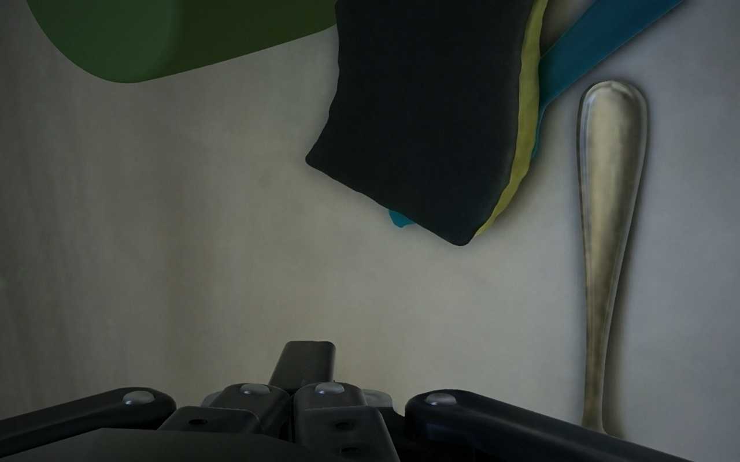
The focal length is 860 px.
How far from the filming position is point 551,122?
28.4cm

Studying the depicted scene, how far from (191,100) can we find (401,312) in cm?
12.2

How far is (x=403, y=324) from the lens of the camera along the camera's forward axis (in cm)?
35.1

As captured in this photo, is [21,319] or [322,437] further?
[21,319]

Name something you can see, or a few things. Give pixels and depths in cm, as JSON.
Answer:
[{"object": "silver fork", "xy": [614, 140], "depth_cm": 27.2}]

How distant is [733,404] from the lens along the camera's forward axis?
0.973 feet

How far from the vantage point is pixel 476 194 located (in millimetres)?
282

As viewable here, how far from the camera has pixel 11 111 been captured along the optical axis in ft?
1.247

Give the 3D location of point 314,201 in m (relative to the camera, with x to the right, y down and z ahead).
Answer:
(-0.022, -0.012, 0.345)

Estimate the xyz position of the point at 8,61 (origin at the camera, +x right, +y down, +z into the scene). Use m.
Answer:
(-0.155, -0.073, 0.371)

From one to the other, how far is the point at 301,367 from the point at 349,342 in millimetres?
205

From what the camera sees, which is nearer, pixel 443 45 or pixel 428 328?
pixel 443 45

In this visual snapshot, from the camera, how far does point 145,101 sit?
364 millimetres

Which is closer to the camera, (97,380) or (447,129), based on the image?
(447,129)

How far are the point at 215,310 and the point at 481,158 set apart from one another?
17.5 cm

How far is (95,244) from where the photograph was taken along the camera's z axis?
41.8 cm

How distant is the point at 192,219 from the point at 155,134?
0.040 metres

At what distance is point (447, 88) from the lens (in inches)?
10.72
